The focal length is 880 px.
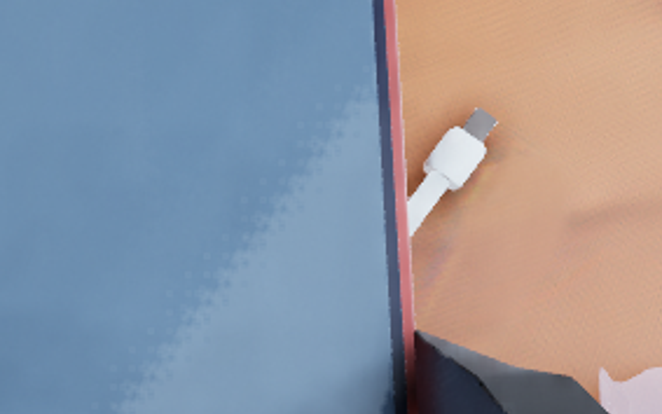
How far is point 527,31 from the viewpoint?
0.822ft

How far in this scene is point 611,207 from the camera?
241 mm

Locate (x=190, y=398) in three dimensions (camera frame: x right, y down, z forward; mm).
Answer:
(-21, 29, 131)

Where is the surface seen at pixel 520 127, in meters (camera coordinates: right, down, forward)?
(0.048, -0.020, 0.243)

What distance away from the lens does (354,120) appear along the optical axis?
0.148 meters

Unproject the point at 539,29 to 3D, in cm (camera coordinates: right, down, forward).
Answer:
(5.3, -4.6, 25.1)

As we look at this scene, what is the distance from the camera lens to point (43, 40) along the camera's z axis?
143mm

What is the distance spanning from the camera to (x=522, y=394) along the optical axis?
11.0cm

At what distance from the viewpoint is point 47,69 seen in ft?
0.464

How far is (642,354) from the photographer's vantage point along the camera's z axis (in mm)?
232

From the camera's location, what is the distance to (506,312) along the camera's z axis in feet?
0.749

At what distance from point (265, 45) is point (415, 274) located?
9.5cm

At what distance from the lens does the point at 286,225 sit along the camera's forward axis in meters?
0.141
